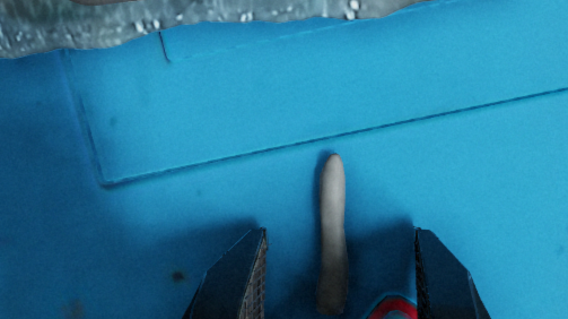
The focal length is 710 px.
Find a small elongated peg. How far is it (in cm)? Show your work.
Pixel: (338, 285)
Endpoints: (330, 315), (336, 154)
Span in the image = √((336 − 330)² + (315 − 154)²) = 161 px
Real span ≈ 3.3 cm
Depth = focal length × real span / span in the image = 710 × 3.3 / 161 = 14.6 cm
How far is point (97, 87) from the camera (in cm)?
14.2
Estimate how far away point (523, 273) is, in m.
0.15
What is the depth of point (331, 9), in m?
0.13
